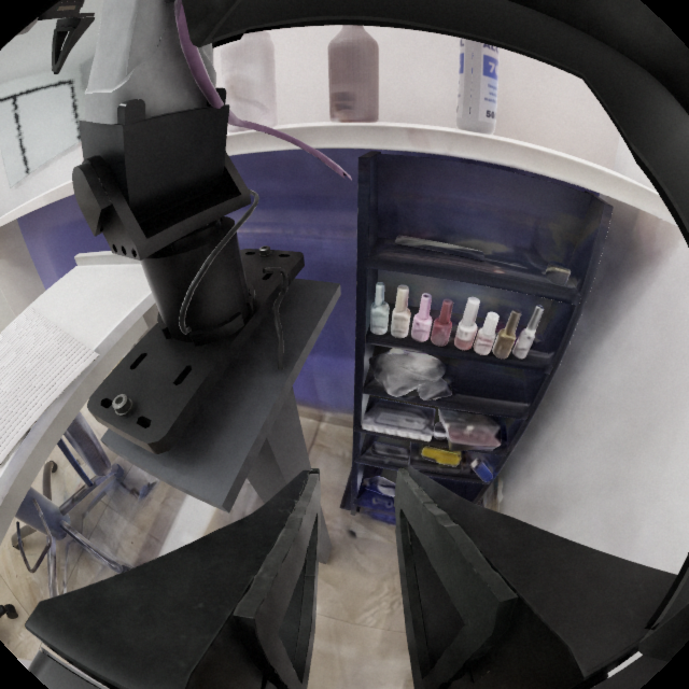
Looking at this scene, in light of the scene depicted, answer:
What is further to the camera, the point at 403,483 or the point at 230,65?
the point at 230,65

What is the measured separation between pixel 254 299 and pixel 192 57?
0.15m

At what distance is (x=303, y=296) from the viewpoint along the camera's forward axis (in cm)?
26.7

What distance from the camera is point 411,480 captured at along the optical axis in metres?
0.07

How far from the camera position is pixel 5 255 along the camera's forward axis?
2.885ft

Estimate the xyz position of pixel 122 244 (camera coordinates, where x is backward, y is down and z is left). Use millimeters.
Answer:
(-125, -50, 113)

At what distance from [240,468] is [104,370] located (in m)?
0.40

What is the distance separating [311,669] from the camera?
475mm

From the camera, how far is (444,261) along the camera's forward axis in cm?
38.3

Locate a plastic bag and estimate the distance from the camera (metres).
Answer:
(391,367), 0.503 metres

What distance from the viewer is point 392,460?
2.068 feet

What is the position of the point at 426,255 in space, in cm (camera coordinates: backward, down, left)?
(-39.4, -11.8, -10.9)

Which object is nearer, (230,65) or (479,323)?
(230,65)

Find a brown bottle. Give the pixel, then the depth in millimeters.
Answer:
(363, 100), 312 millimeters

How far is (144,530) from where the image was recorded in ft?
2.39

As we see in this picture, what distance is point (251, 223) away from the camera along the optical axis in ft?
2.20

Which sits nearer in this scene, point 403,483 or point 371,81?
point 403,483

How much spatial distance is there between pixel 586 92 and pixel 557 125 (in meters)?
0.09

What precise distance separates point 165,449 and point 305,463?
24.5 centimetres
